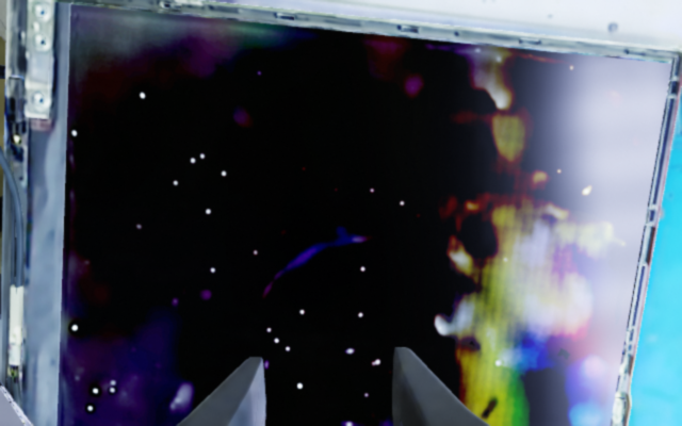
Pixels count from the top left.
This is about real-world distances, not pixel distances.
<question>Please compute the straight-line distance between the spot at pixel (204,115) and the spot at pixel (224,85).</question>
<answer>1.2 cm.</answer>
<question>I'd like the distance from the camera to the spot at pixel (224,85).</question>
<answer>19.3 cm.</answer>
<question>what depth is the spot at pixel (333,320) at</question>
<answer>20.4 cm.</answer>
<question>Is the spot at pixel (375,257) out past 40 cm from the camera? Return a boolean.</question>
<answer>False</answer>
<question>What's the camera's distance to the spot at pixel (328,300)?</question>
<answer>20.3 cm.</answer>
